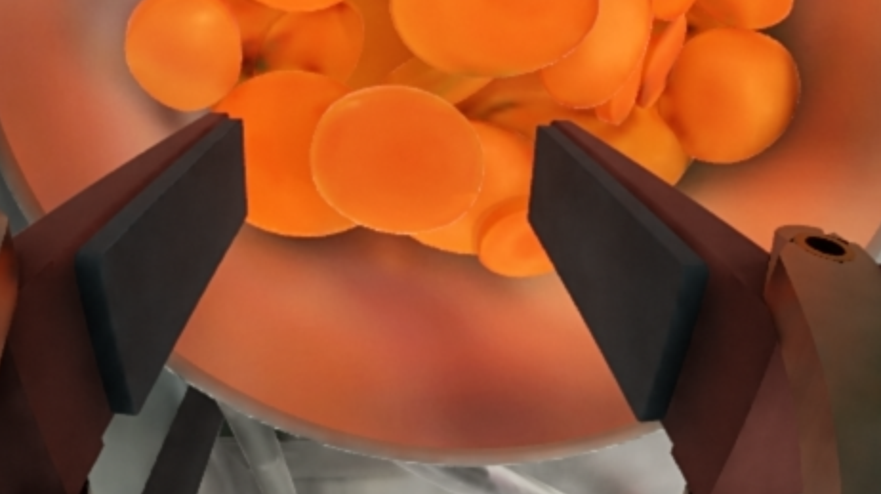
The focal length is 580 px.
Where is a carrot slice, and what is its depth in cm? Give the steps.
Pixel: (361, 153)
Endpoints: (310, 160), (484, 160)
Size in pixels = 484 − 310 = 174 px
Physical size ≈ 3.8 cm
Distance = focal length × physical size ÷ size in pixels = 580 × 3.8 ÷ 174 = 12.7 cm
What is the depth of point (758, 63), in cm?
13.9
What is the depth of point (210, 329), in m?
0.13
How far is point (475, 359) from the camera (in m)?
0.15
